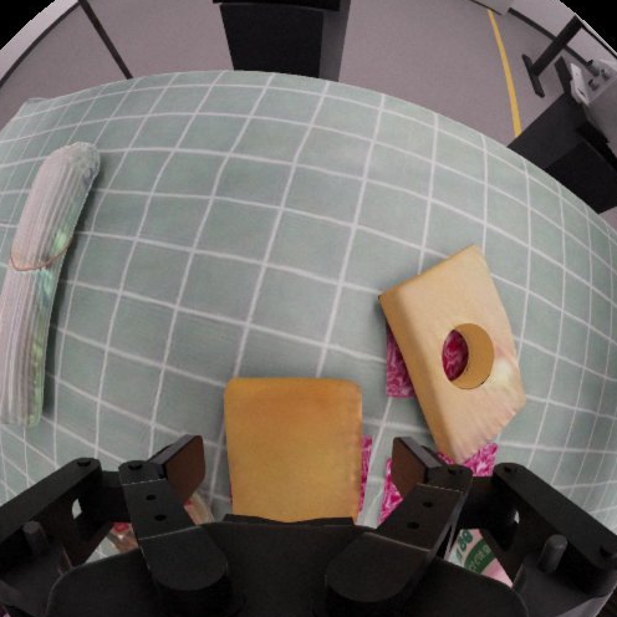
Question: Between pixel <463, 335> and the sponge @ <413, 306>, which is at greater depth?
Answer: pixel <463, 335>

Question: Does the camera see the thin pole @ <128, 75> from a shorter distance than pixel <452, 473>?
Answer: no

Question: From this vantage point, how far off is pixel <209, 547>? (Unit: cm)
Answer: around 3.2 cm

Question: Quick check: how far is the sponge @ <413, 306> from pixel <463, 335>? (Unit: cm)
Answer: around 5.7 cm

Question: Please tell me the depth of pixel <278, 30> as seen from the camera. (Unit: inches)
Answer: around 10.1 in

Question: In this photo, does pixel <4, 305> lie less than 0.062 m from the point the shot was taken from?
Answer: no

